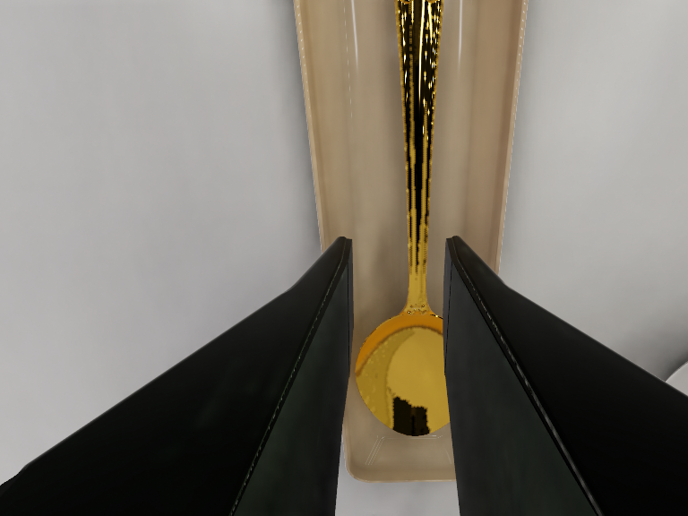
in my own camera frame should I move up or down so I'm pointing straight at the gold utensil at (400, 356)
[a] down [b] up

a

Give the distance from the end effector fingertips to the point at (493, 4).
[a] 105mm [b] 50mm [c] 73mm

c

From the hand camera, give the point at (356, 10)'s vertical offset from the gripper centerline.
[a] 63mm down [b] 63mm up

b

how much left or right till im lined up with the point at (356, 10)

11mm to the left

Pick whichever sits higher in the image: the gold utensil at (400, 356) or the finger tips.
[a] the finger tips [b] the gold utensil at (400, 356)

a

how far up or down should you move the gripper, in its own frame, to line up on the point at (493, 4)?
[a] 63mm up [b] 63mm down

a

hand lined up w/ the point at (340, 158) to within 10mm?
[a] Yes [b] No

b

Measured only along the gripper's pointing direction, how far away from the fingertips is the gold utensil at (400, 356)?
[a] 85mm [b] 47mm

b

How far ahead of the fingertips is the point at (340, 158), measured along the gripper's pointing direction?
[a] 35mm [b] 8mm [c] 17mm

a

